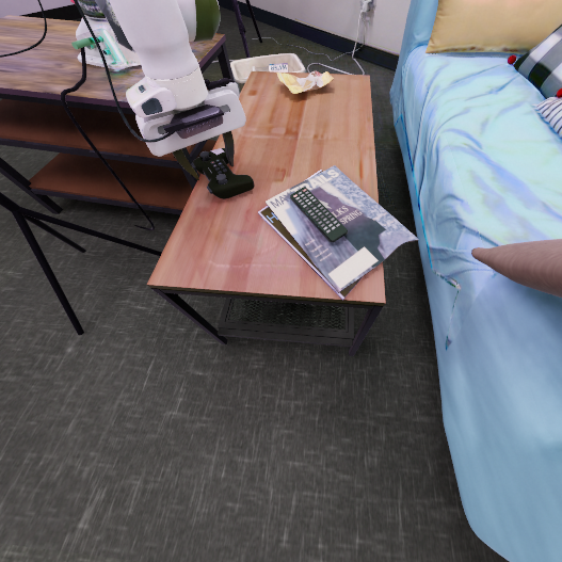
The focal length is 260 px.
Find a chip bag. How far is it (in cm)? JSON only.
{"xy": [309, 81], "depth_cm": 86.2}
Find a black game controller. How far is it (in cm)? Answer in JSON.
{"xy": [226, 186], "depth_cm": 58.0}
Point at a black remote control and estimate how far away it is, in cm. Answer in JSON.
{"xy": [299, 199], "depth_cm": 56.9}
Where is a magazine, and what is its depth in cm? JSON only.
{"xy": [286, 236], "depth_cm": 54.1}
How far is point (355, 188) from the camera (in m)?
0.614
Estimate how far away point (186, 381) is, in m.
0.815
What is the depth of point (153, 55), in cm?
38.3
